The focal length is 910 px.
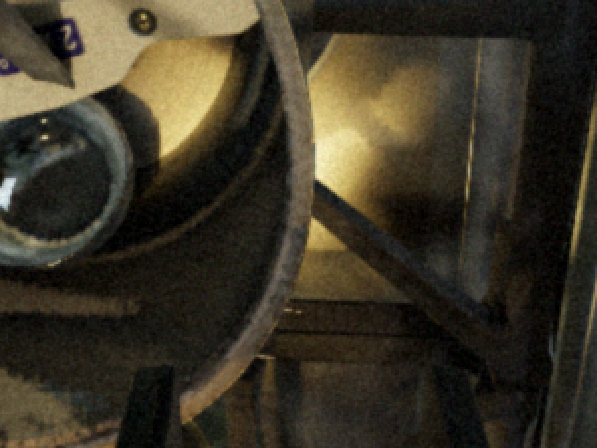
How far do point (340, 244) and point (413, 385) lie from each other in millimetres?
83

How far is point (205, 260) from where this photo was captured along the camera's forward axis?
24.8 centimetres

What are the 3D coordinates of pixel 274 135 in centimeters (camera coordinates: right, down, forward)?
(-0.7, -2.5, 25.7)

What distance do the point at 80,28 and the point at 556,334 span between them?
20.5 cm

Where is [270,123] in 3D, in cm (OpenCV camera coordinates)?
(-0.8, -2.9, 25.9)

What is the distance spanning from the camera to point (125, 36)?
0.24 metres

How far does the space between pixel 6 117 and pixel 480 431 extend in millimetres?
180

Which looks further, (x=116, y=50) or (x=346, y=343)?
(x=346, y=343)

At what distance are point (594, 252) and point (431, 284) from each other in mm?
56

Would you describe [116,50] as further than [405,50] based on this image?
No

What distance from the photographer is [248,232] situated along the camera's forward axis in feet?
0.76

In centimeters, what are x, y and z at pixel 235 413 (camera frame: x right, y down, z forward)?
(-2.4, 7.0, 33.6)

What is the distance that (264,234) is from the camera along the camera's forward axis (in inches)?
8.29

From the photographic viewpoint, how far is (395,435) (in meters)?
0.44

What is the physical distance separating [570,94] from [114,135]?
133mm

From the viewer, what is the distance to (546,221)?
11.22 inches

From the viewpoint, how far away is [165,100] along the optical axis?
0.27 metres

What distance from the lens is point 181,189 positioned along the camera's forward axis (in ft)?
0.91

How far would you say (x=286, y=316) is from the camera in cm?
34.6
